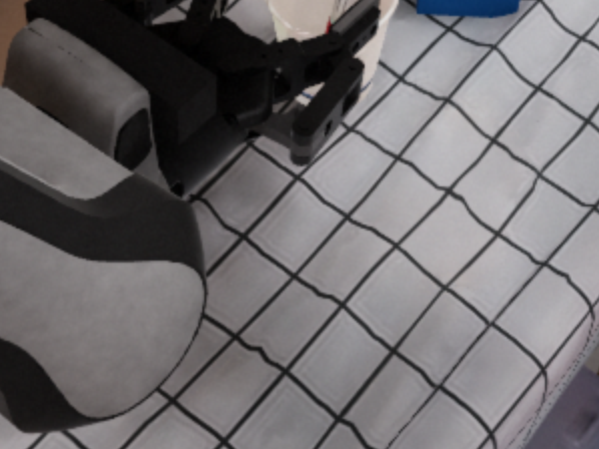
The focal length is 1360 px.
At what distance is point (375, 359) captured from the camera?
0.729 meters

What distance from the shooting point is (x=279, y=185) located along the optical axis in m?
0.784

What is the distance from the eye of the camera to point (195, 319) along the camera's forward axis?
0.503 meters

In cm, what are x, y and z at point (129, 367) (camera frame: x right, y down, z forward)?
(-5.9, 5.0, 47.9)

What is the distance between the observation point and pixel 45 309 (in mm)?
439

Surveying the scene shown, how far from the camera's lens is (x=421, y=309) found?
0.744m

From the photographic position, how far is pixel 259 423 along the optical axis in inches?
27.94

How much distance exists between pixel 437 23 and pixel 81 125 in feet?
1.068

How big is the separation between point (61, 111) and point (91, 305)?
0.154 metres

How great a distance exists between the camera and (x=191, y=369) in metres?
0.729

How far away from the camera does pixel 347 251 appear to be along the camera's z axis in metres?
0.759

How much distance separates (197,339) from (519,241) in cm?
18.9

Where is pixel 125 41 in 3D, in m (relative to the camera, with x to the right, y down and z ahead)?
(-0.076, -0.080, 0.596)

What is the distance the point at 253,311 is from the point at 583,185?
20.6 centimetres

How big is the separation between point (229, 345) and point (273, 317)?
0.028 metres

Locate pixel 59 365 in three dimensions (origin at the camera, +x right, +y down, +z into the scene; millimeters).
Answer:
(-80, 47, 459)

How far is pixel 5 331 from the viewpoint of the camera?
1.417 ft
